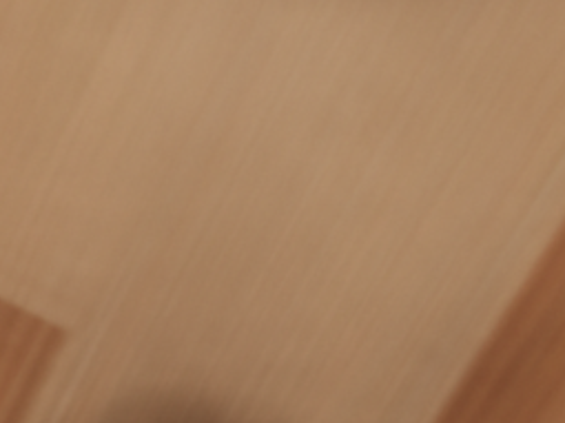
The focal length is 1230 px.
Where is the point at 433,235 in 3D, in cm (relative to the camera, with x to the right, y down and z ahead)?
(2.3, 0.4, 18.7)

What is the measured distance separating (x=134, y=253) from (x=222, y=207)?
0.015m

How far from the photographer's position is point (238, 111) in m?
0.180

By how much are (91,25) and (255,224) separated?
0.124 feet

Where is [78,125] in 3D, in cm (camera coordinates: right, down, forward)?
(-3.0, -1.3, 18.0)

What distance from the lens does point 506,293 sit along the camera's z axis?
0.623 feet

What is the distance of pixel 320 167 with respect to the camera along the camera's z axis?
18.3 cm

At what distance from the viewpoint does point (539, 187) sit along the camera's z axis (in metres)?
0.185

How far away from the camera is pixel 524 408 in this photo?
0.643ft

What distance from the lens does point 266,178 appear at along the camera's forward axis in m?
0.183

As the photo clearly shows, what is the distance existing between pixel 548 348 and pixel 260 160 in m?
0.054

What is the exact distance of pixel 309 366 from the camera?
19.3 centimetres

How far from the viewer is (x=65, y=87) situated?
17.8cm

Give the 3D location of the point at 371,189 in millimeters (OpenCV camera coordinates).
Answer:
(13, -3, 184)

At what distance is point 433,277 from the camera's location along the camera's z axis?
18.9 centimetres

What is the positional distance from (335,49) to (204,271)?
39 mm
